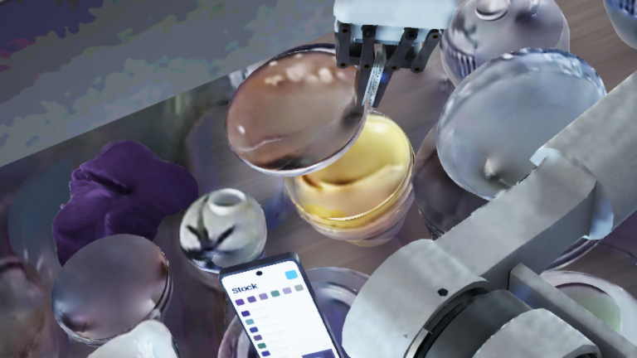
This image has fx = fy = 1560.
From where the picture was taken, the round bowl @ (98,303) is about 1.67 metres away.
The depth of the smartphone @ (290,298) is 1.39 metres.
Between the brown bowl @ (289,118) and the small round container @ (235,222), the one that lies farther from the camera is the small round container.
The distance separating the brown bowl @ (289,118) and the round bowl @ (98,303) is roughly 0.39 metres.
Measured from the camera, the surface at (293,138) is 1.39 metres away.
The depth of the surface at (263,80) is 1.42 metres.
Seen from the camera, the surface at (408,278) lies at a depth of 0.77 metres.
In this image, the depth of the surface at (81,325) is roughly 1.65 metres.
